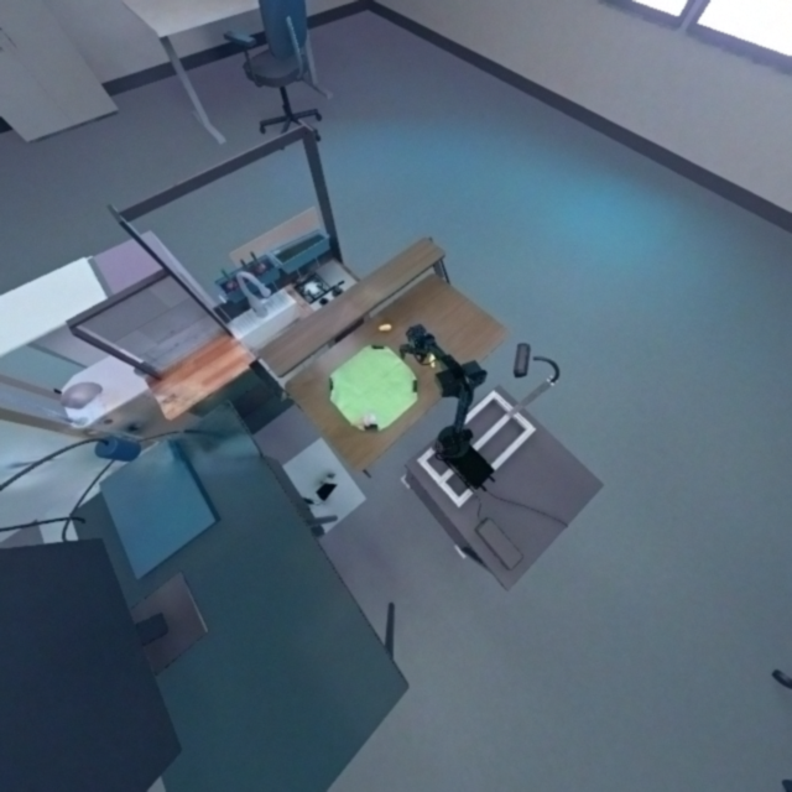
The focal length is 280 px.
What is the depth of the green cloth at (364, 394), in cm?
103.5
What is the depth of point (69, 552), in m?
0.69
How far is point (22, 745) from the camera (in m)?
0.45
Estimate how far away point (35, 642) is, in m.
0.54
